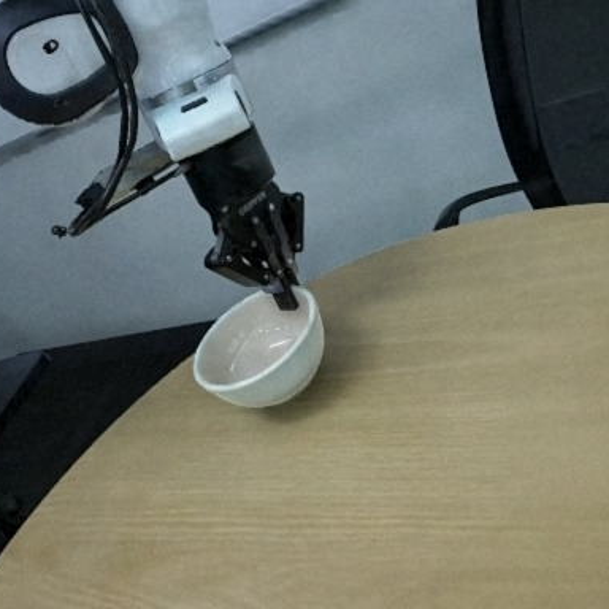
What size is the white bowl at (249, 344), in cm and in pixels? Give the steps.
Actual size ≈ 12.9 cm
Edge pixels: (193, 359), (323, 339)
Apparent size = √((323 - 193)² + (359 - 339)²) = 132 px
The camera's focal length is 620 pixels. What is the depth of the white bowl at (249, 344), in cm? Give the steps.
Distance = focal length × actual size / apparent size = 620 × 12.9 / 132 = 60.6 cm
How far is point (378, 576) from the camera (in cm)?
41.9
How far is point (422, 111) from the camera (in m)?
1.313
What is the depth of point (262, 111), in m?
1.424
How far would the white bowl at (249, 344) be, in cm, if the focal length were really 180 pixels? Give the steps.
Distance = focal length × actual size / apparent size = 180 × 12.9 / 132 = 17.6 cm
